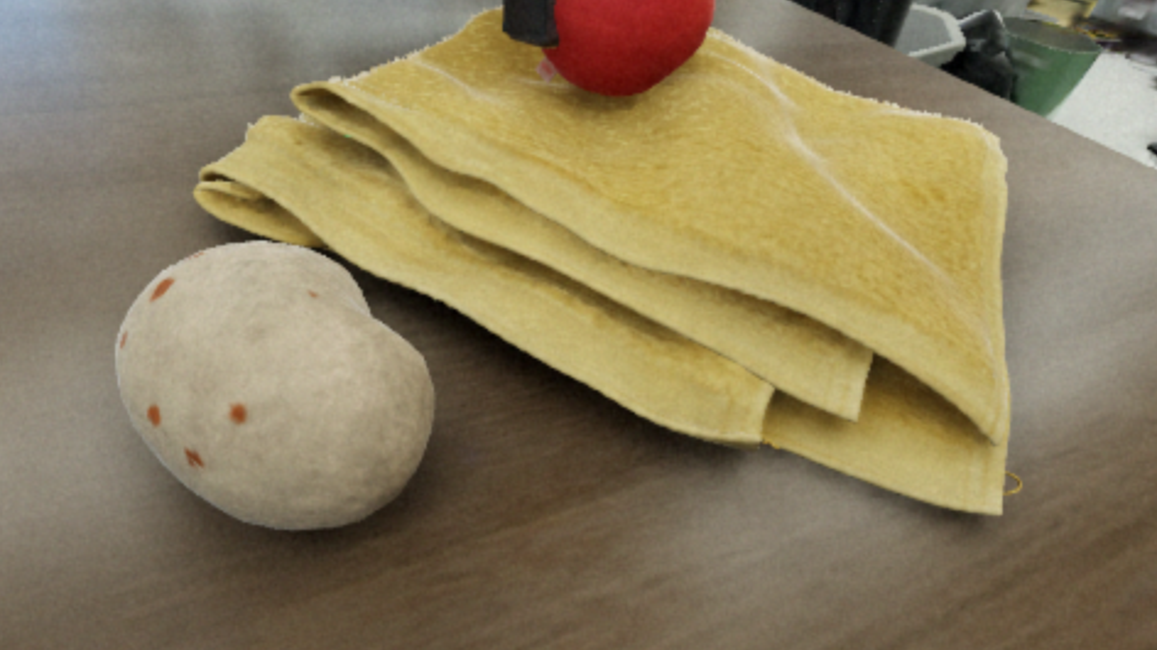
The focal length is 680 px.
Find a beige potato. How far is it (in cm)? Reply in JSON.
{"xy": [229, 378], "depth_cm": 8.9}
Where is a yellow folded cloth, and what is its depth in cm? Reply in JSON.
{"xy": [677, 226], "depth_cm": 15.4}
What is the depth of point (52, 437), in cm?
11.8
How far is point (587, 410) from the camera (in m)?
0.137
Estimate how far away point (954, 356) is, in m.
0.140
